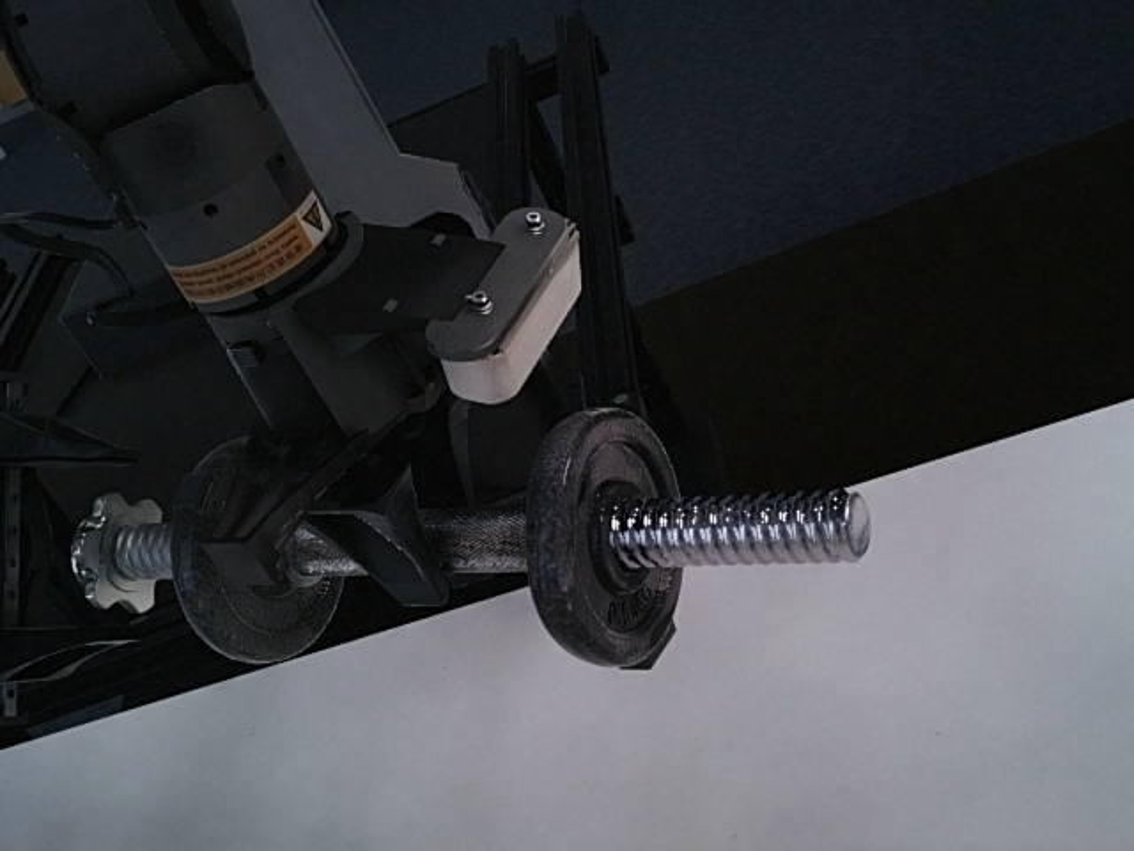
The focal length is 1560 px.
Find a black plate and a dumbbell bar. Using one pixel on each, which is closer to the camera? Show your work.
Black plate: pixel (642, 607), depth ≈ 57.0 cm
Dumbbell bar: pixel (840, 530), depth ≈ 50.2 cm
Compare the depths: 50.2 < 57.0
Answer: dumbbell bar
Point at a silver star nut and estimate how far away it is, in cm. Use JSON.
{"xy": [142, 598], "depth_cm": 69.4}
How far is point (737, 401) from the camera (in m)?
2.214
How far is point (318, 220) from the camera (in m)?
0.516
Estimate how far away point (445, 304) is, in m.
0.496
